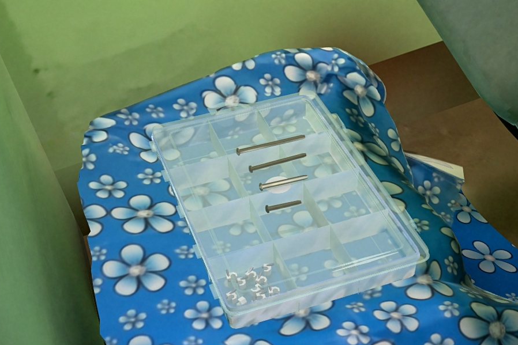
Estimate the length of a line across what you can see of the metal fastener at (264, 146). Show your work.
Actual size: about 7.7 cm
Endpoints: (236, 152), (305, 138)
Size in the image = sqrt((305 - 236)^2 + (152 - 138)^2) = 70 px
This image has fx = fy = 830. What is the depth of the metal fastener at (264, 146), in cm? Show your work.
Distance = focal length * actual size / size in the image = 830 * 7.7 / 70 = 91.3 cm
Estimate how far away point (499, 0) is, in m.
0.472
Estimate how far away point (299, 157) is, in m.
0.848
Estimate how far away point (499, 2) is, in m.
0.472
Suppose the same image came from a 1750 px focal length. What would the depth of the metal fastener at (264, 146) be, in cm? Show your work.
Distance = focal length * actual size / size in the image = 1750 * 7.7 / 70 = 192.5 cm
